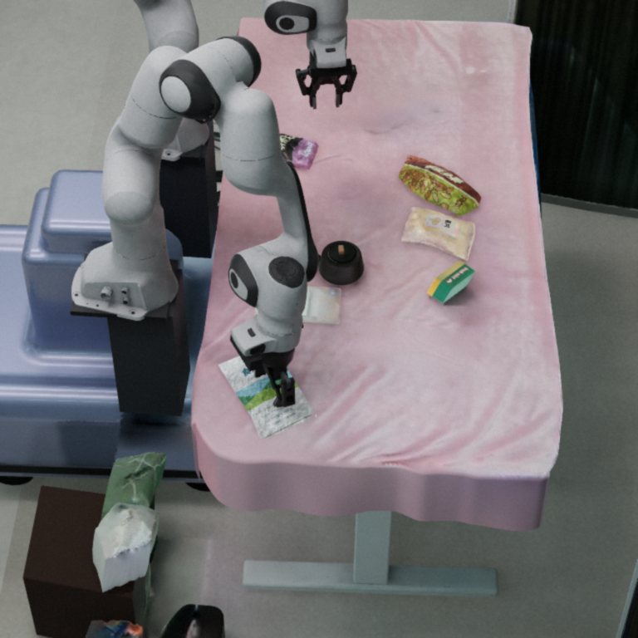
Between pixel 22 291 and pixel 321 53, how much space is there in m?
0.997

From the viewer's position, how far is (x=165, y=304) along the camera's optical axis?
3289mm

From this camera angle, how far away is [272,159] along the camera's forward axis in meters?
2.842

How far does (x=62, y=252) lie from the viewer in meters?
3.462

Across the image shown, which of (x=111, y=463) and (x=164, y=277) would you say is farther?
(x=111, y=463)

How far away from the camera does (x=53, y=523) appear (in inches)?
138.43

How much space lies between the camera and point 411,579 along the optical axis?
144.56 inches

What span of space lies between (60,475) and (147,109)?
1.167m

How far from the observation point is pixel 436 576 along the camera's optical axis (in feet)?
12.063

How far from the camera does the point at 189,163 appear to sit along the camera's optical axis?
3635 mm

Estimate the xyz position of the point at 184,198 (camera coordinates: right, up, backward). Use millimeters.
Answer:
(-320, 287, -3719)

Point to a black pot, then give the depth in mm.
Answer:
(339, 277), 3319 mm

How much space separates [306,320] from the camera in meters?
3.271

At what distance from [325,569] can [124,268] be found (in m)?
0.936

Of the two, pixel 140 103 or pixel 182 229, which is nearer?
pixel 140 103

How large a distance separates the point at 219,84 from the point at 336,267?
0.641 meters

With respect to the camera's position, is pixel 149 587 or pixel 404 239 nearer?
pixel 404 239

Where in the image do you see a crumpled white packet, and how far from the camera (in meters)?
(121, 538), 3.351 meters

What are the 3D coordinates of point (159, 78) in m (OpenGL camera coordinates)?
(-0.292, 0.439, -2.864)
